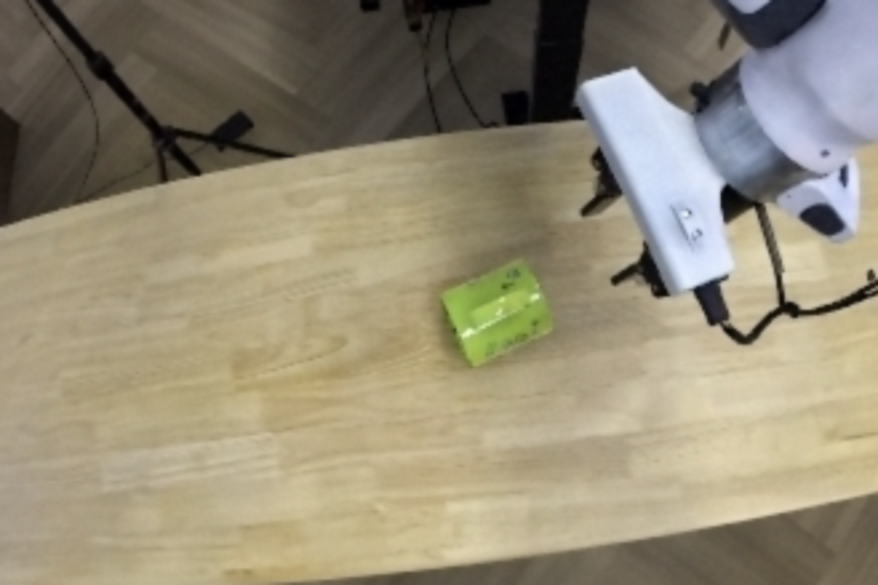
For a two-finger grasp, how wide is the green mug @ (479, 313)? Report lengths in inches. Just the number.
3.8
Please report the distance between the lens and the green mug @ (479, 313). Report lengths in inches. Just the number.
26.0
